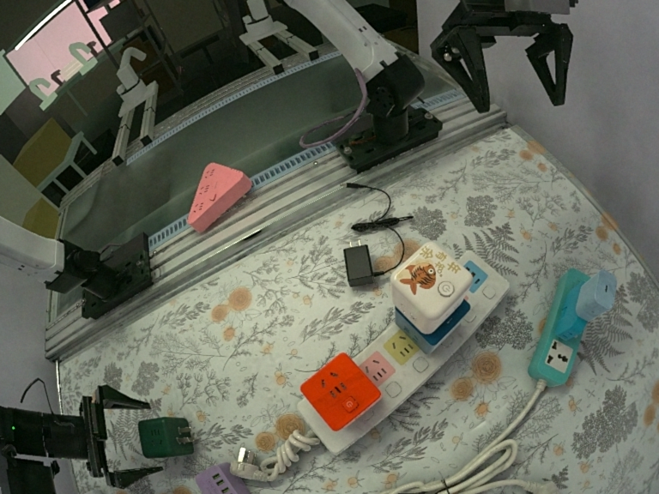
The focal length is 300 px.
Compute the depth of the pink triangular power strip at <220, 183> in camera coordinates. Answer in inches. 20.1 inches
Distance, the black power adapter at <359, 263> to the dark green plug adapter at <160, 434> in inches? 14.1 inches
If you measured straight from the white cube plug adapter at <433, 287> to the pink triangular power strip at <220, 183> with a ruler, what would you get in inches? 16.5 inches
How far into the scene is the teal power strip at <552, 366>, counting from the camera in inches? 10.6 inches
